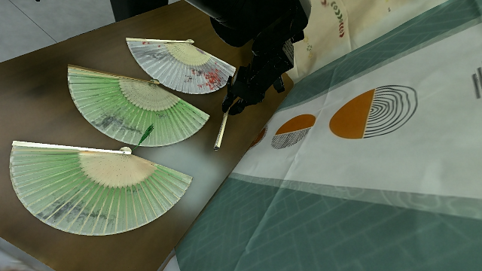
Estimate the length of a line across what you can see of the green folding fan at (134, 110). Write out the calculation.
Real size ~ 19.2 cm
Opposite edges: (129, 144), (140, 79)
Size in pixels = sqrt((140 - 129)**2 + (144 - 79)**2) = 66 px
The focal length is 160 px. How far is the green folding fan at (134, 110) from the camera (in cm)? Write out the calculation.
Depth = focal length * real size / size in pixels = 160 * 19.2 / 66 = 46.5 cm
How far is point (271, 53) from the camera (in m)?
0.269
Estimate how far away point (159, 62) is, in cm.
52.6
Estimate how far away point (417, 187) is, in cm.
18.0
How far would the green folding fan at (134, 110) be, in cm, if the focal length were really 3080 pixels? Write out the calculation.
Depth = focal length * real size / size in pixels = 3080 * 19.2 / 66 = 896.0 cm
